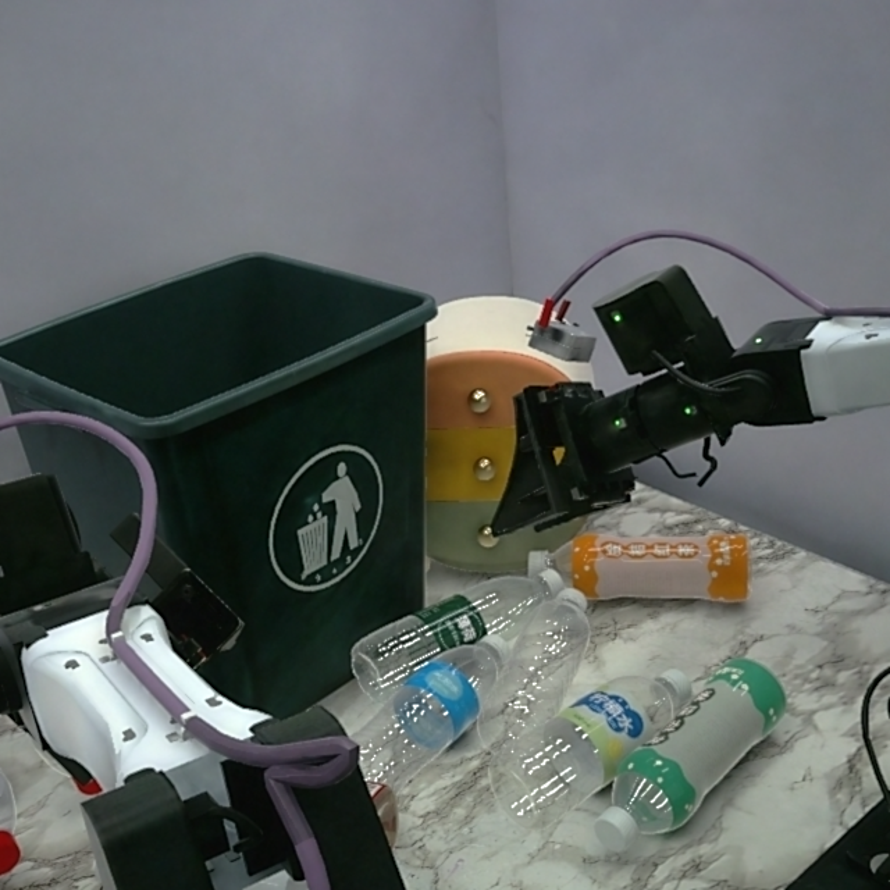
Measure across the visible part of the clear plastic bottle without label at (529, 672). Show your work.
Real size ≈ 5.9 cm
Edges: (506, 661), (567, 692)
Apparent size = √((567 − 506)² + (692 − 661)²) = 68 px
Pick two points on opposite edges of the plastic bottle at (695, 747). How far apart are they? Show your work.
Real size ≈ 5.8 cm
Edges: (669, 721), (722, 775)
Apparent size = √((722 − 669)² + (775 − 721)²) = 76 px
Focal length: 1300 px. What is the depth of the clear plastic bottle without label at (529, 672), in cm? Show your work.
Depth = focal length × real size / apparent size = 1300 × 5.9 / 68 = 112.8 cm
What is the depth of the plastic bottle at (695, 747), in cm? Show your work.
Depth = focal length × real size / apparent size = 1300 × 5.8 / 76 = 99.2 cm
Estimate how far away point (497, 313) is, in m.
1.355
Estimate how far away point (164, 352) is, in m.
1.249
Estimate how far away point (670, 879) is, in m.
0.978
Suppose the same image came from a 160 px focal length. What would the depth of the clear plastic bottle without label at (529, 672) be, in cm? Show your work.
Depth = focal length × real size / apparent size = 160 × 5.9 / 68 = 13.9 cm
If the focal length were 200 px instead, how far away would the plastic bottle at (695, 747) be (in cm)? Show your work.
Depth = focal length × real size / apparent size = 200 × 5.8 / 76 = 15.3 cm
